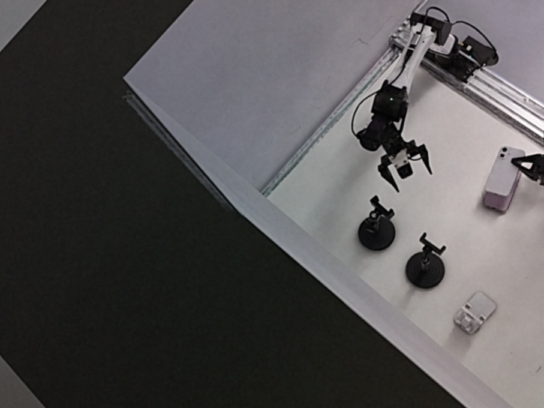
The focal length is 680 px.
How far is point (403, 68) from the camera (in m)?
1.750
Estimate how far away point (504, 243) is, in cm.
200.6
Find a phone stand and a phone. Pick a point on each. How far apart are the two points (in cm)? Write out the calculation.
Phone stand: pixel (481, 305), depth: about 196.7 cm
Phone: pixel (504, 185), depth: about 195.5 cm
Difference across the image: about 35.4 cm
Depth difference = 196.7 - 195.5 = 1.2 cm
Total distance = sqrt(difference across the image^2 + depth difference^2) = sqrt(35.4^2 + 1.2^2) = 35.4 cm
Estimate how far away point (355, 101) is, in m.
2.247
